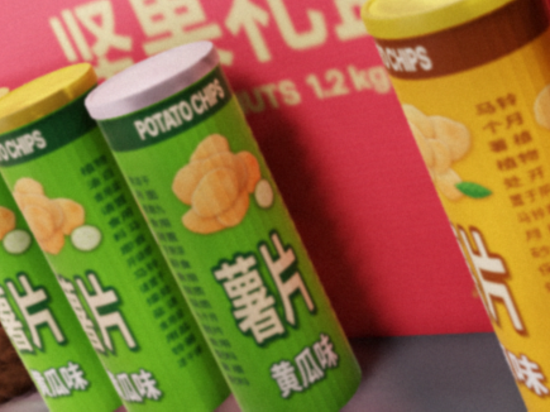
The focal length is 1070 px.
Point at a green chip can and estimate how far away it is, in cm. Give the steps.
Pixel: (245, 245)
Edge pixels: (178, 283), (295, 228)
Apparent size = √((295 - 178)² + (283 - 228)²) = 129 px
Physical size ≈ 6.8 cm
Depth = focal length × physical size / apparent size = 1070 × 6.8 / 129 = 56.4 cm
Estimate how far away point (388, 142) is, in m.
0.555
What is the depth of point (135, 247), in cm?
59.3
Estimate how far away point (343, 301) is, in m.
0.624
